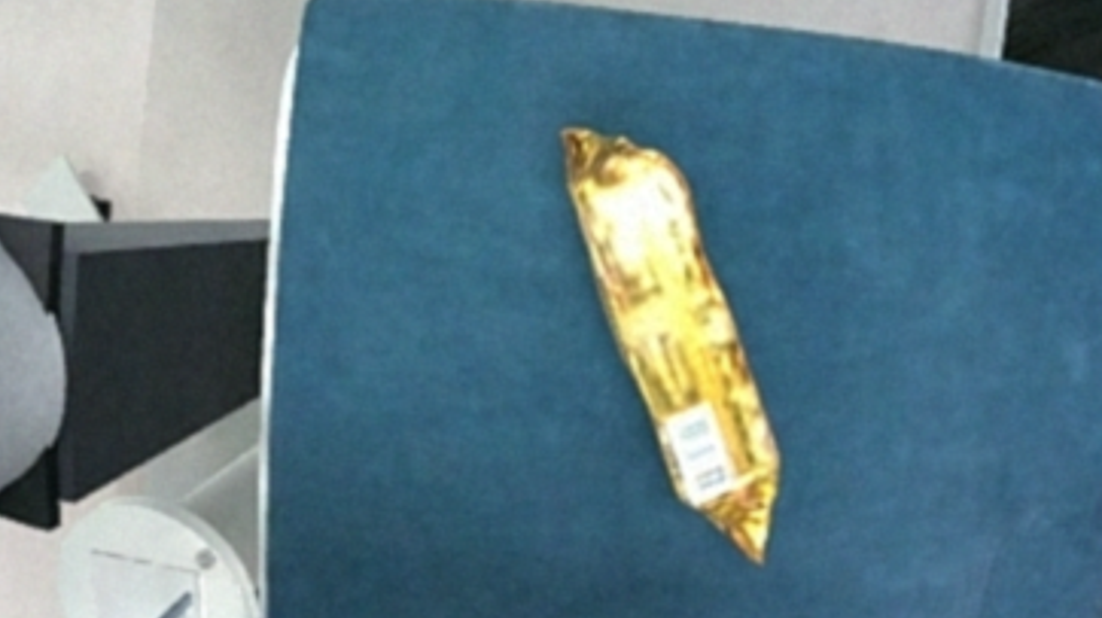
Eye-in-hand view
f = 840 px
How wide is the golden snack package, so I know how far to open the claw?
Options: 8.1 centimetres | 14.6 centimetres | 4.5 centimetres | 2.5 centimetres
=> 4.5 centimetres
